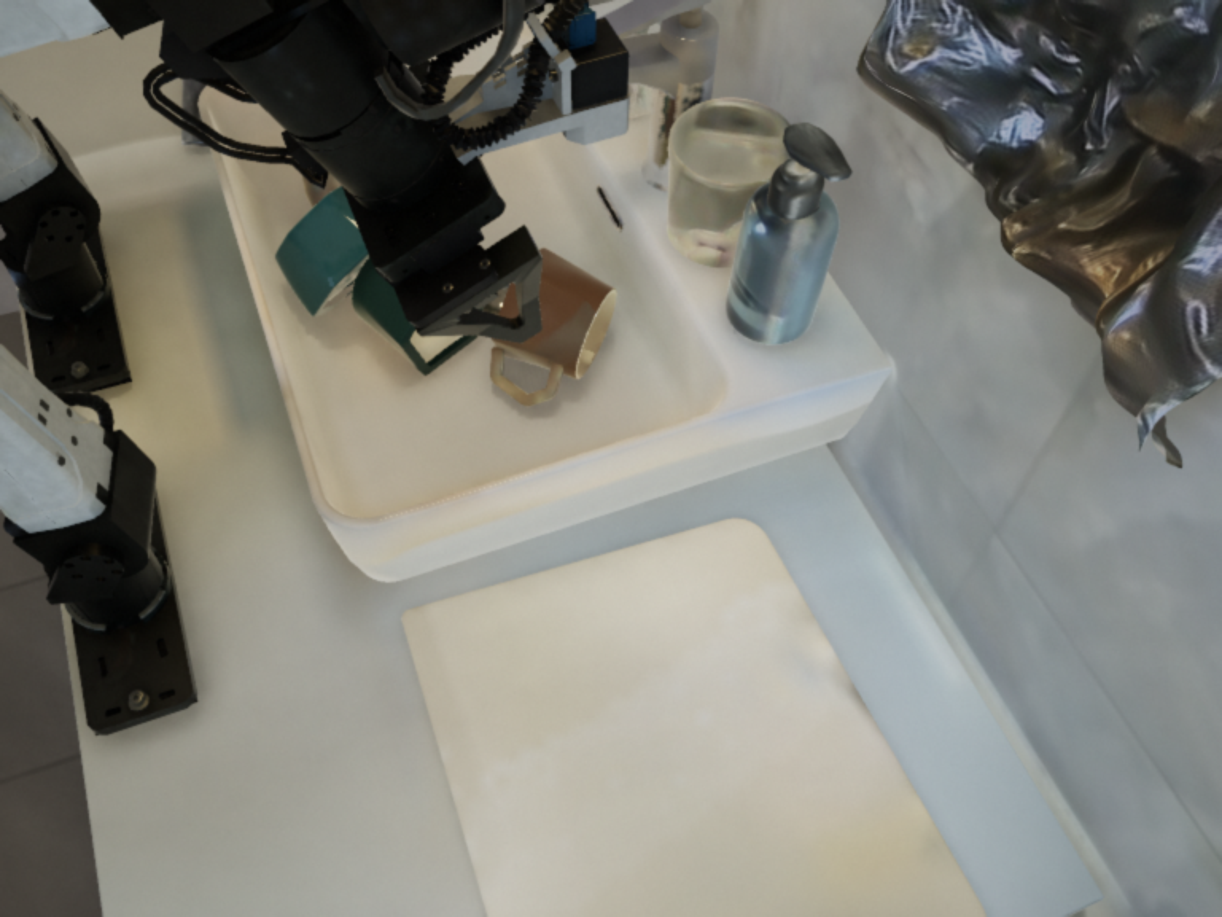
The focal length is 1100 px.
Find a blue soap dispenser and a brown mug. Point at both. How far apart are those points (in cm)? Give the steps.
Blue soap dispenser: at (799, 257), depth ≈ 73.4 cm
Brown mug: at (583, 301), depth ≈ 84.3 cm
Offset across the image ≈ 14.8 cm
Depth offset = 84.3 - 73.4 = 10.9 cm
Total distance = √(offset across the image² + depth offset²) = √(14.8² + 10.9²) = 18.4 cm
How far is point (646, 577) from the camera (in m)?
0.83
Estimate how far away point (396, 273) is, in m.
0.50
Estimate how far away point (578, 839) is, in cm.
72.2
